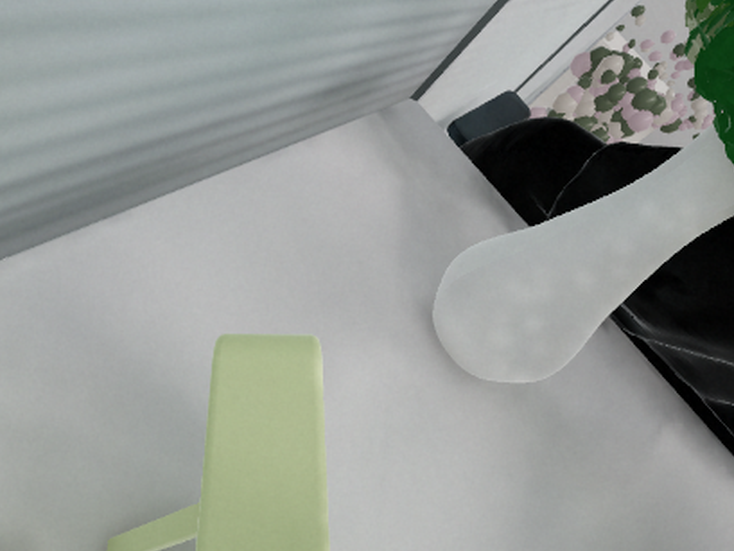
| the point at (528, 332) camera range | 38.9 cm |
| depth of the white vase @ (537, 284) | 38.5 cm |
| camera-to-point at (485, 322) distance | 39.5 cm |
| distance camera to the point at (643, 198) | 36.2 cm |
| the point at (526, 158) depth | 65.3 cm |
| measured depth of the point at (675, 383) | 67.3 cm |
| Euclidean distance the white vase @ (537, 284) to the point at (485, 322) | 3.9 cm |
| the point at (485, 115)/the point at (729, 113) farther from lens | The point at (485, 115) |
